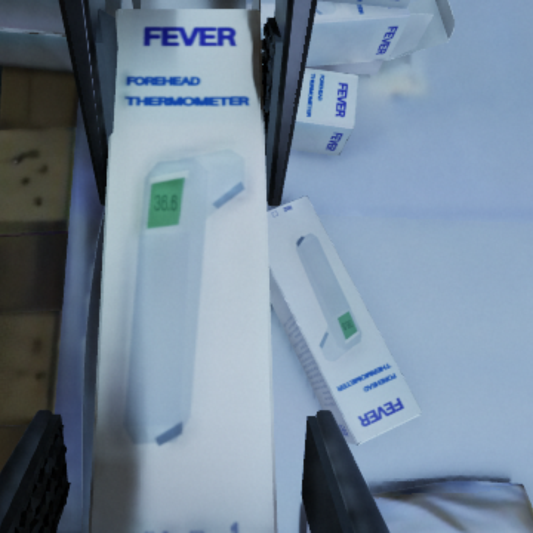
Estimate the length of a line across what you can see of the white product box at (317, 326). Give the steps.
True span: about 5.8 cm
Edge pixels: (290, 341), (364, 302)
Span in the image = sqrt((364 - 290)^2 + (341 - 302)^2) = 84 px
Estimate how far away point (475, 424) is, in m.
0.357
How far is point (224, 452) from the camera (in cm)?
13.0
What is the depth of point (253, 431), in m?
0.131
